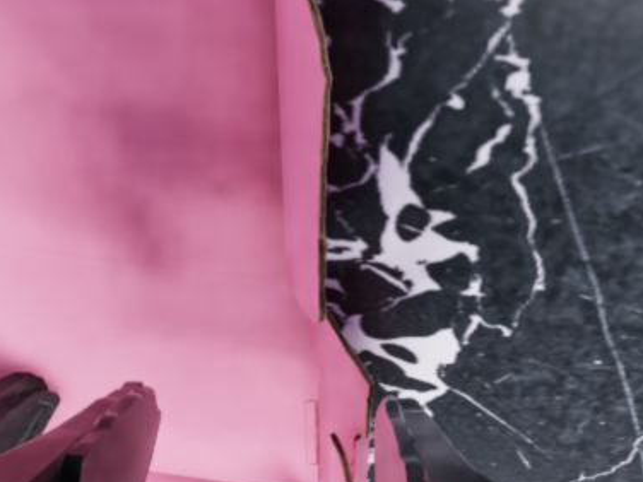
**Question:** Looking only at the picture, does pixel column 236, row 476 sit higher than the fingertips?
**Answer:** nope

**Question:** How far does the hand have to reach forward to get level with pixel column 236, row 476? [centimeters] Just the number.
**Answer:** 3

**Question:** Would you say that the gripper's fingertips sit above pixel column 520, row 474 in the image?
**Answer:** yep

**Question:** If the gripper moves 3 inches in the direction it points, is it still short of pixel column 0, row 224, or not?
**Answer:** nope

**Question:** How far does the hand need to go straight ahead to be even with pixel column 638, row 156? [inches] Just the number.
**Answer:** 1

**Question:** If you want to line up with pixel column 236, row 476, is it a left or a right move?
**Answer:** left

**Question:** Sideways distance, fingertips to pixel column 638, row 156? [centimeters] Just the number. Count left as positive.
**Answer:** -6

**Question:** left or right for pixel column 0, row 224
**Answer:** left

